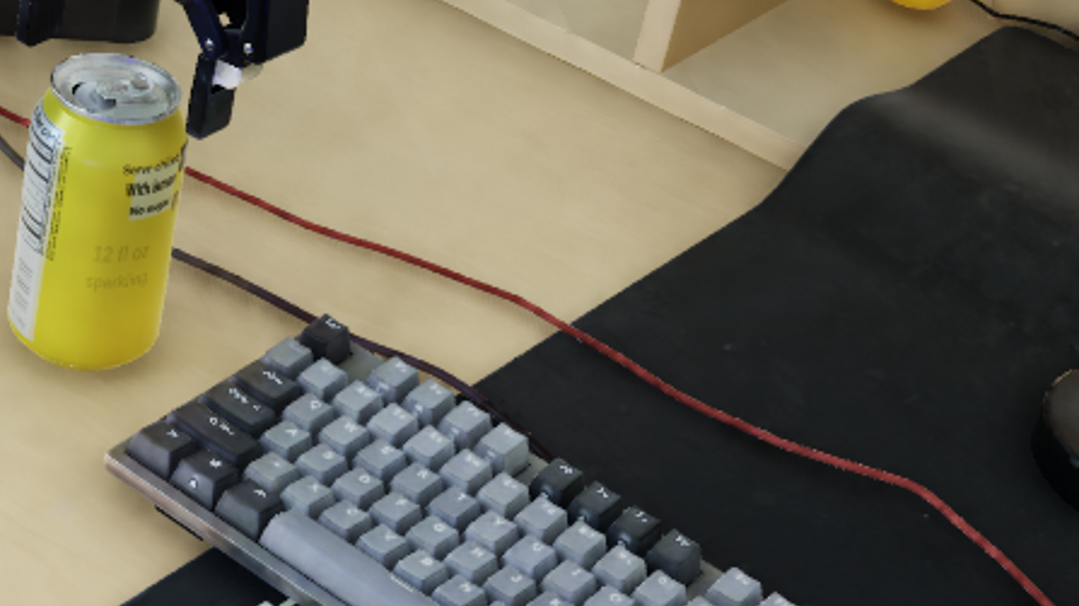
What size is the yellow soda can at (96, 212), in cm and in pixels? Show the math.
Physical span ≈ 13.3 cm
Endpoints: (73, 368), (121, 55)
Apparent span = √((121 - 73)² + (368 - 55)²) = 317 px
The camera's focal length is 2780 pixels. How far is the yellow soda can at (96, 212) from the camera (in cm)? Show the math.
Distance = focal length · physical span / apparent span = 2780 · 13.3 / 317 = 116.6 cm
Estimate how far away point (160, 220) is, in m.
1.15
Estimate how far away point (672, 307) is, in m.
1.30
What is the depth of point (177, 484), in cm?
109.1
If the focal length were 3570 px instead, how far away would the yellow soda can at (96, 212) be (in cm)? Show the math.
Distance = focal length · physical span / apparent span = 3570 · 13.3 / 317 = 149.8 cm
